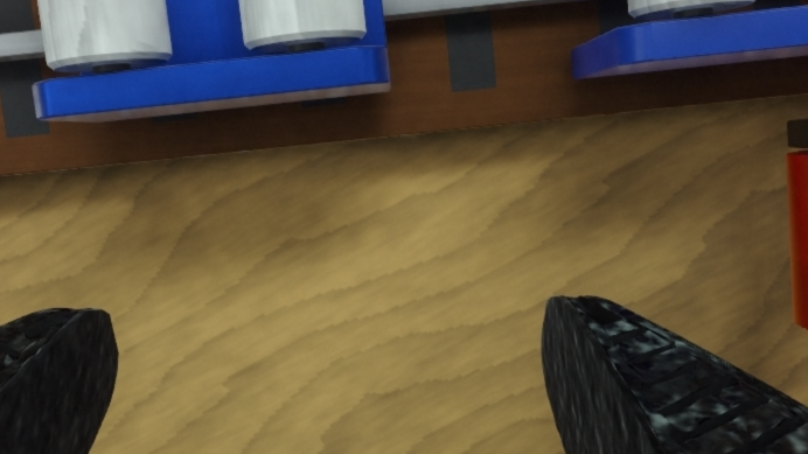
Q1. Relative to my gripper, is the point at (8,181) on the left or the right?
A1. left

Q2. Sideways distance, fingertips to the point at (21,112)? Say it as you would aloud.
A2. left forty-two millimetres

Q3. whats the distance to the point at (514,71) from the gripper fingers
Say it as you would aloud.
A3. forty-six millimetres

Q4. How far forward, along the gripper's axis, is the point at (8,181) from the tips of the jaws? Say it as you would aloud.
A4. forty-one millimetres

